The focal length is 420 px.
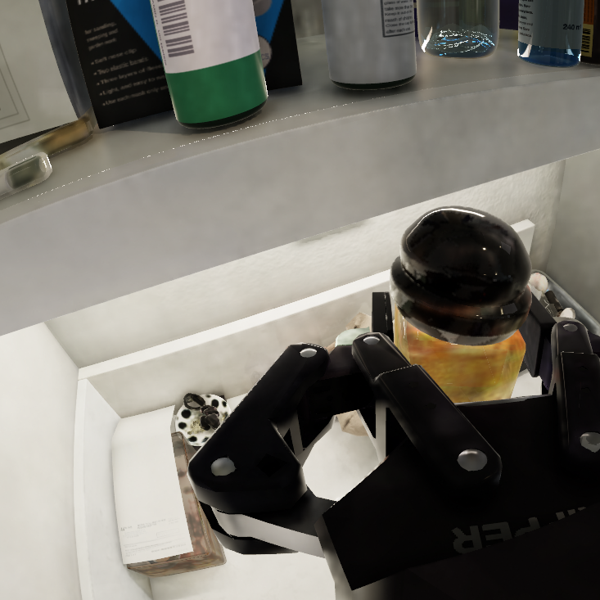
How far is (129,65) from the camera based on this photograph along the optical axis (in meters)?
0.198

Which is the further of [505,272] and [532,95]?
[532,95]

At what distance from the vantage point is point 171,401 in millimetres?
690

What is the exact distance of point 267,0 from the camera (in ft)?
0.587

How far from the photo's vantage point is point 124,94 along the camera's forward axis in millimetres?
209

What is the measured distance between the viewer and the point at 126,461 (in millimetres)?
572

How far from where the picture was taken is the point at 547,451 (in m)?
0.074

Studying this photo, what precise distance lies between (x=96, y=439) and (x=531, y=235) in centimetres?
82.7

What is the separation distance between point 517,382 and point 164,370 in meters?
0.577

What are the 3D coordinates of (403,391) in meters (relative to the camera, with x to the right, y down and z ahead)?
(0.023, 0.022, 0.092)

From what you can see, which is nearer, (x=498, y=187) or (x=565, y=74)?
(x=565, y=74)

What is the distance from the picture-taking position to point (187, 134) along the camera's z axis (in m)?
0.188

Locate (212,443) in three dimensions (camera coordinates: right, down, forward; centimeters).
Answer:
(-2.0, 3.2, 8.8)

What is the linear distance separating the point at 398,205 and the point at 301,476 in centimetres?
16.1

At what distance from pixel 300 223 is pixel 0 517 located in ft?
1.355

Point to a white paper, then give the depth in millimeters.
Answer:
(154,526), 492 millimeters

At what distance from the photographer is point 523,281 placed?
0.108 m

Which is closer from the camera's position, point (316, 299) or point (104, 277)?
point (104, 277)
